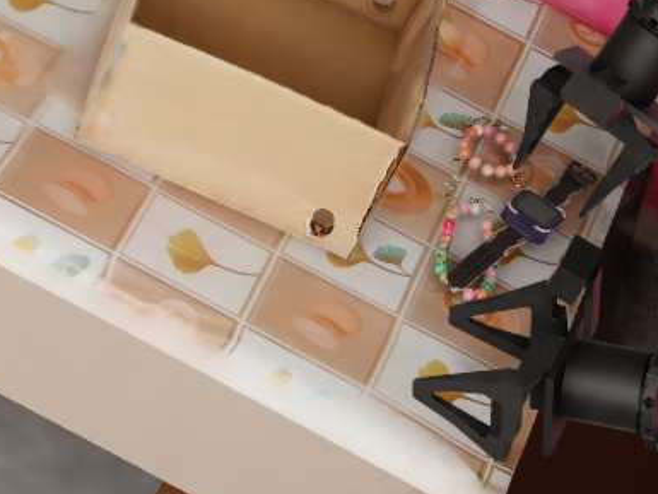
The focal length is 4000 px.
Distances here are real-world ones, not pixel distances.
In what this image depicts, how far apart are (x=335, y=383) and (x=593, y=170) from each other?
42.8 centimetres

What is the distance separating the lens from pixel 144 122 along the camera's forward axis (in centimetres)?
295.4

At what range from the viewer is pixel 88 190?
2931 mm

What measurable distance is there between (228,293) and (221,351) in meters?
0.060

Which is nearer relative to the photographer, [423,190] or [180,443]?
[180,443]

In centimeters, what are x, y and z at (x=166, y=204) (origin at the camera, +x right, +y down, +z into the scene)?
(-12.0, -3.2, 296.0)

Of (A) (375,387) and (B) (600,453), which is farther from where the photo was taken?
(B) (600,453)

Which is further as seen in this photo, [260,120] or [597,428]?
[597,428]

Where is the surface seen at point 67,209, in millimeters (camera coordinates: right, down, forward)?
(-190, -27, 2901)

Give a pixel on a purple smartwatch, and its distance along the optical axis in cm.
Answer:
(532, 212), 311.0 cm

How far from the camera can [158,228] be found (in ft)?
9.618

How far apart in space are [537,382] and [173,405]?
0.963ft

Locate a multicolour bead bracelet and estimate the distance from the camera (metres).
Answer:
(440, 258), 3.034 metres

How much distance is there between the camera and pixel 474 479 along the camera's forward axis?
2870 millimetres

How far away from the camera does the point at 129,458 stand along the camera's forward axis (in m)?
2.927

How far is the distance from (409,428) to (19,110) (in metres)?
0.383

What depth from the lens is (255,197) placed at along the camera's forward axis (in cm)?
298.0

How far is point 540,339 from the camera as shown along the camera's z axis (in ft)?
9.040

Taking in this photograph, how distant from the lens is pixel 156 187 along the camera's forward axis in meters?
2.972

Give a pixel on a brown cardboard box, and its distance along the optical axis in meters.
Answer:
[284,14], 3.194 meters
